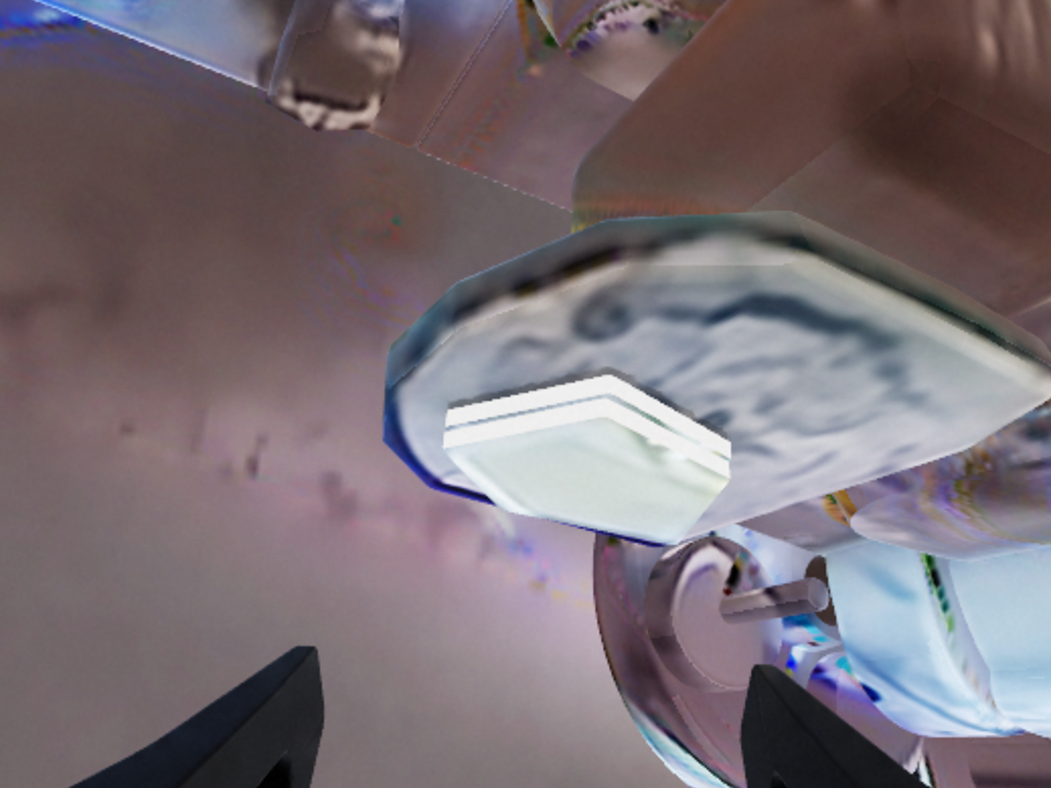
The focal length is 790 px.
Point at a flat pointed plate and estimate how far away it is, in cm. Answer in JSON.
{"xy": [855, 359], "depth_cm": 10.3}
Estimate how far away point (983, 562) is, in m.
0.166
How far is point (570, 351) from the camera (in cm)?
10.8
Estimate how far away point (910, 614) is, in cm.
18.6
